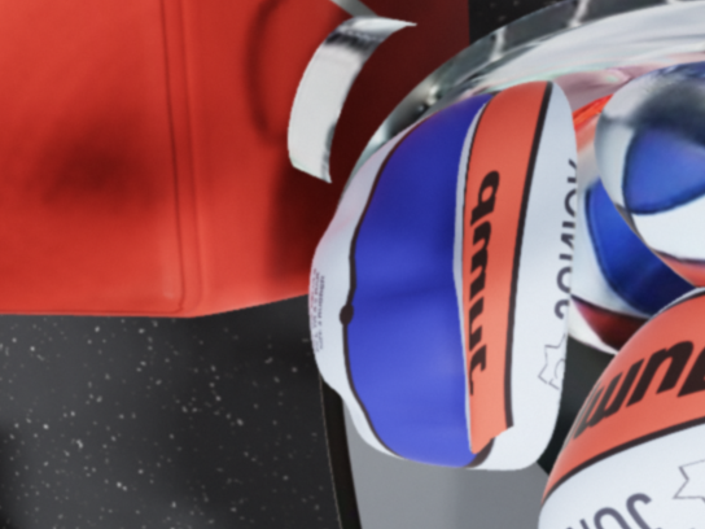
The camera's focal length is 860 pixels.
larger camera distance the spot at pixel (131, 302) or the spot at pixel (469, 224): the spot at pixel (131, 302)
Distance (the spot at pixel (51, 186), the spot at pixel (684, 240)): 275 mm
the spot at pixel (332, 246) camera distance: 350 mm
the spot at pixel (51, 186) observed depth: 377 mm
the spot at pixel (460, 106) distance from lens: 340 mm
